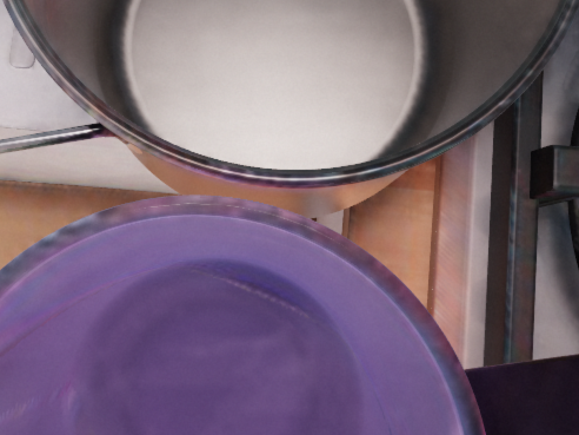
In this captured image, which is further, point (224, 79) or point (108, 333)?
point (224, 79)

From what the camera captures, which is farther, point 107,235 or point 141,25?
point 141,25

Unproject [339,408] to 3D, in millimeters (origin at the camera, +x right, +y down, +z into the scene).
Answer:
(8, 30, 100)

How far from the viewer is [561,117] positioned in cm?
15.3

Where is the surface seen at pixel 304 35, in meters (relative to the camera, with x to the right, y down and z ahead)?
(0.004, -0.046, 0.160)

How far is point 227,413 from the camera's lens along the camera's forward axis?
102 mm

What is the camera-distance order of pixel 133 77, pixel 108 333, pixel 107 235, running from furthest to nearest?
pixel 133 77
pixel 108 333
pixel 107 235

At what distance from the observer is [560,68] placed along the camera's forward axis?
0.506ft

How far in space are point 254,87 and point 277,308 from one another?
0.07m

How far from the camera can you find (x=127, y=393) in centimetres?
10.1

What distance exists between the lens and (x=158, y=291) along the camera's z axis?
0.329 ft

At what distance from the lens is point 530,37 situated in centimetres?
10.4

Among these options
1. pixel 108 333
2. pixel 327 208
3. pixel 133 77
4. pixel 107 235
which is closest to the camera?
pixel 107 235

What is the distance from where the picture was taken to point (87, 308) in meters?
0.09

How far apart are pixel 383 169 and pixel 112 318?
0.156 feet

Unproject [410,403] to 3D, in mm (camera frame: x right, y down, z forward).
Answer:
(13, 21, 72)

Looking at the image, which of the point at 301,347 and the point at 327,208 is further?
the point at 327,208

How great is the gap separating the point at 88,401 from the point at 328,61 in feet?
0.33

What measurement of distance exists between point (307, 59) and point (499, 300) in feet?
0.24

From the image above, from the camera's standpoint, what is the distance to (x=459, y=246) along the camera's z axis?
0.488 feet

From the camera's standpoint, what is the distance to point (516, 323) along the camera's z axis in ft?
0.44

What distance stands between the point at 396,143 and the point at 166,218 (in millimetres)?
107

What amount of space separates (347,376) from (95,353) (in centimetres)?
4.0
